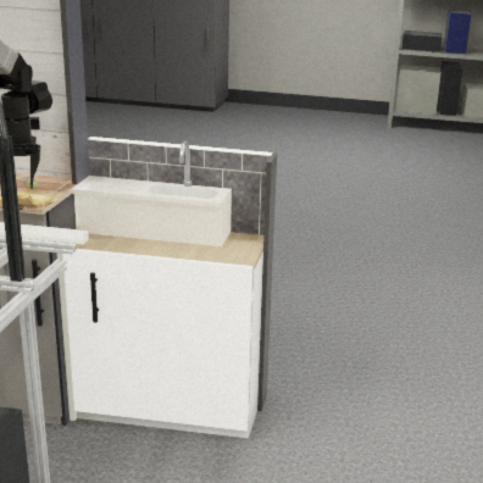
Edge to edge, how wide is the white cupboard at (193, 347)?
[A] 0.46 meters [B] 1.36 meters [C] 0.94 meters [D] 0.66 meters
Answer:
[A]
